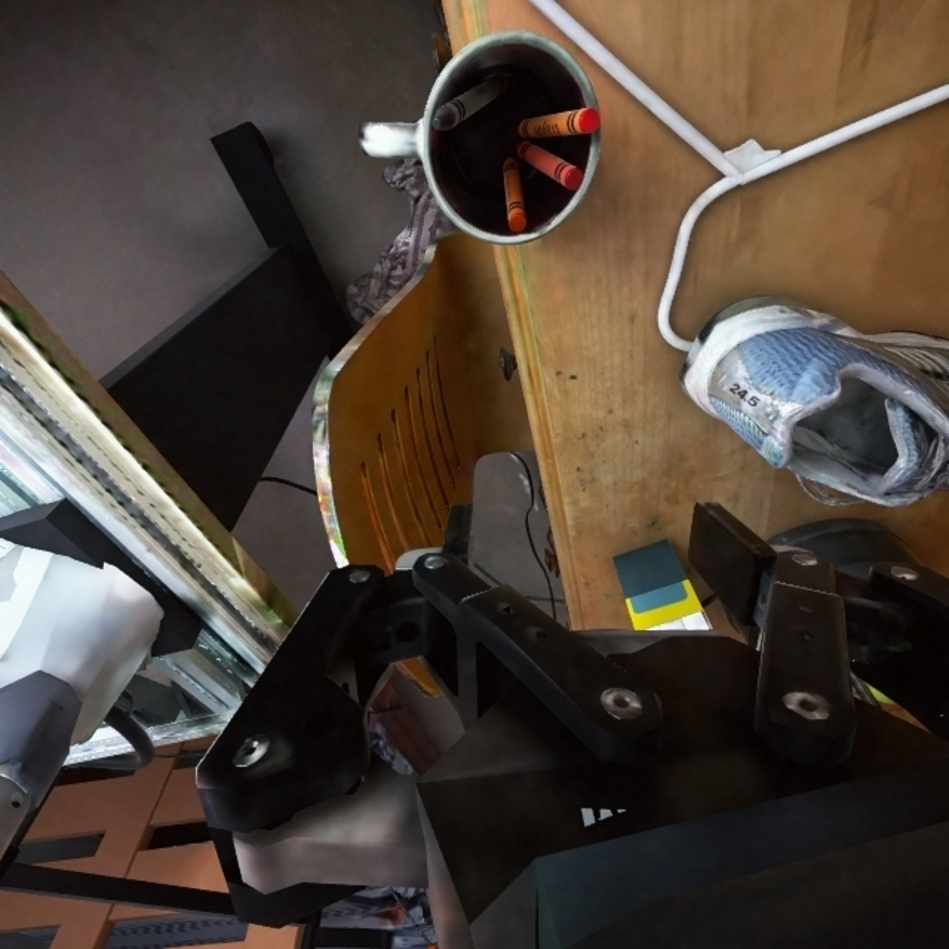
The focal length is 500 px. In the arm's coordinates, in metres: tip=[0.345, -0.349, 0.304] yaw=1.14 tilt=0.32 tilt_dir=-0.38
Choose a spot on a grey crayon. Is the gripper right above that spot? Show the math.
Grey crayon: pixel (454, 108)
Going straight down, the gripper lands at: (519, 311)
Error right in the picture ≈ -0.038 m
Error up in the picture ≈ 0.112 m
Picture right, in the arm's axes = (cos(yaw), sin(yaw)) = (cos(1.14), sin(1.14)) = (0.418, 0.909)
Picture up, in the arm's axes = (-sin(yaw), cos(yaw)) = (-0.909, 0.418)
Move = error right × picture right + error up × picture up = -0.038 × (0.418, 0.909) + 0.112 × (-0.909, 0.418) = (-0.118, 0.012) m
Goal = tip + move = (0.345, -0.349) + (-0.118, 0.012) = (0.227, -0.337) m
Length of the move = √((-0.118)² + 0.012²) = 0.119 m
Lined up (within 0.02 m)? 0.119 ≥ 0.02, so no
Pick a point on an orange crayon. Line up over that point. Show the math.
Orange crayon: pixel (562, 125)
Going straight down, the gripper lands at: (519, 311)
Error right in the picture ≈ 0.006 m
Error up in the picture ≈ 0.106 m
Picture right, in the arm's axes = (cos(yaw), sin(yaw)) = (cos(1.14), sin(1.14)) = (0.418, 0.909)
Picture up, in the arm's axes = (-sin(yaw), cos(yaw)) = (-0.909, 0.418)
Move = error right × picture right + error up × picture up = 0.006 × (0.418, 0.909) + 0.106 × (-0.909, 0.418) = (-0.094, 0.050) m
Goal = tip + move = (0.345, -0.349) + (-0.094, 0.050) = (0.251, -0.299) m
Length of the move = √((-0.094)² + 0.050²) = 0.106 m
Lined up before moving (within 0.02 m)? 0.106 ≥ 0.02, so no
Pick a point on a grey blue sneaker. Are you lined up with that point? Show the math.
Grey blue sneaker: pixel (783, 398)
Going straight down, the gripper lands at: (519, 311)
Error right in the picture ≈ 0.135 m
Error up in the picture ≈ -0.016 m
Picture right, in the arm's axes = (cos(yaw), sin(yaw)) = (cos(1.14), sin(1.14)) = (0.418, 0.909)
Picture up, in the arm's axes = (-sin(yaw), cos(yaw)) = (-0.909, 0.418)
Move = error right × picture right + error up × picture up = 0.135 × (0.418, 0.909) + (-0.016) × (-0.909, 0.418) = (0.071, 0.116) m
Goal = tip + move = (0.345, -0.349) + (0.071, 0.116) = (0.416, -0.233) m
Length of the move = √(0.071² + 0.116²) = 0.136 m
Lined up (within 0.02 m)? 0.136 ≥ 0.02, so no
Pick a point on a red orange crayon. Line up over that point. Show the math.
Red orange crayon: pixel (568, 174)
Going straight down, the gripper lands at: (519, 311)
Error right in the picture ≈ 0.008 m
Error up in the picture ≈ 0.090 m
Picture right, in the arm's axes = (cos(yaw), sin(yaw)) = (cos(1.14), sin(1.14)) = (0.418, 0.909)
Picture up, in the arm's axes = (-sin(yaw), cos(yaw)) = (-0.909, 0.418)
Move = error right × picture right + error up × picture up = 0.008 × (0.418, 0.909) + 0.090 × (-0.909, 0.418) = (-0.078, 0.045) m
Goal = tip + move = (0.345, -0.349) + (-0.078, 0.045) = (0.267, -0.304) m
Length of the move = √((-0.078)² + 0.045²) = 0.090 m
Lined up before moving (within 0.02 m)? 0.090 ≥ 0.02, so no
